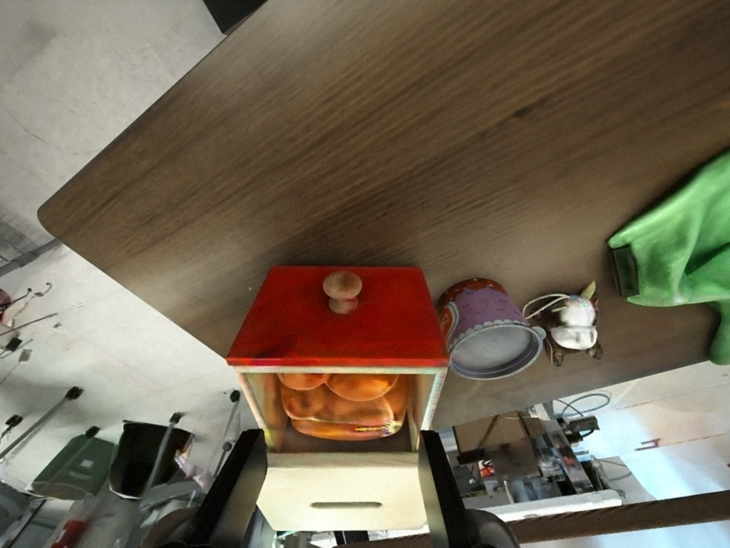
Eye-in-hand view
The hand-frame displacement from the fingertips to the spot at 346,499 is 1 centimeter left, 13 centimeters down and 8 centimeters forward.
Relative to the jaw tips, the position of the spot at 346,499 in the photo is lower.
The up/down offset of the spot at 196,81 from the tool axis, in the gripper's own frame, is 16 centimeters up.
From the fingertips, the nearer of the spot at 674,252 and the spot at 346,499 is the spot at 346,499.
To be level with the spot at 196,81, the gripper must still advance 8 centimeters.
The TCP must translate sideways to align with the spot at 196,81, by 8 centimeters left.
